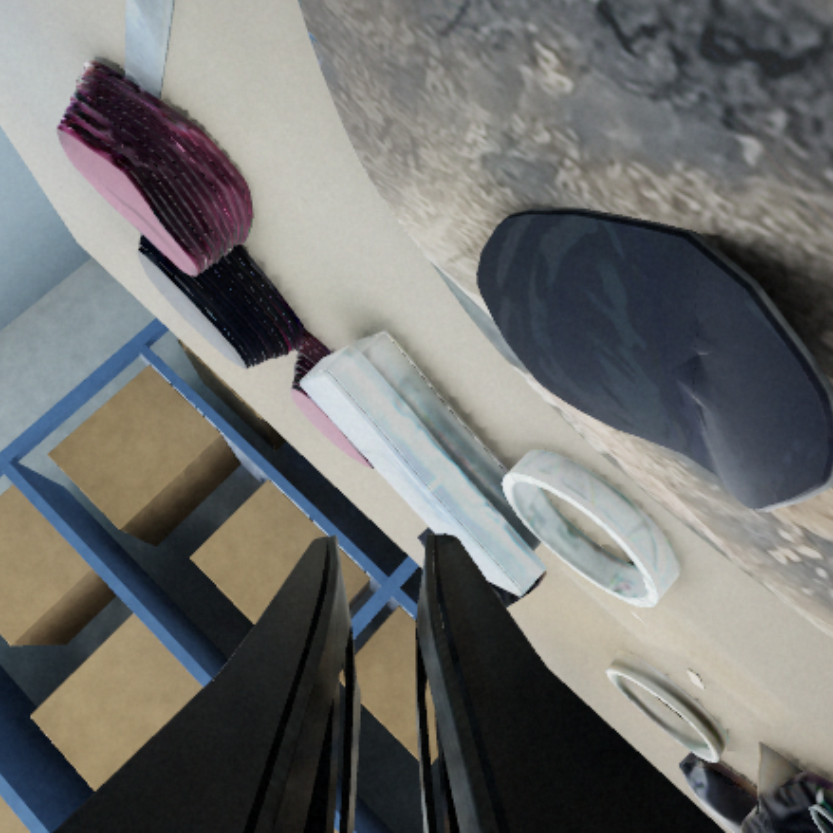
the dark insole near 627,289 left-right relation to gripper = right
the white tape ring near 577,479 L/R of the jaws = right
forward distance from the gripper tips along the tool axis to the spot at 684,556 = 6.5 inches
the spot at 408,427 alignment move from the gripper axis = 0.6 inches right, 5.5 inches down
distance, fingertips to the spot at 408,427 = 11.1 inches
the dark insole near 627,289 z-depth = 7.2 inches
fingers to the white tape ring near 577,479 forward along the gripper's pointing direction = 7.3 inches
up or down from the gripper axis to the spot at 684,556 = down
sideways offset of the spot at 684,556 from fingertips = 5.3 inches right
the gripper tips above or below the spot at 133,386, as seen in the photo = below
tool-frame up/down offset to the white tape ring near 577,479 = 5.0 inches down
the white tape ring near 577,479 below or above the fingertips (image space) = above
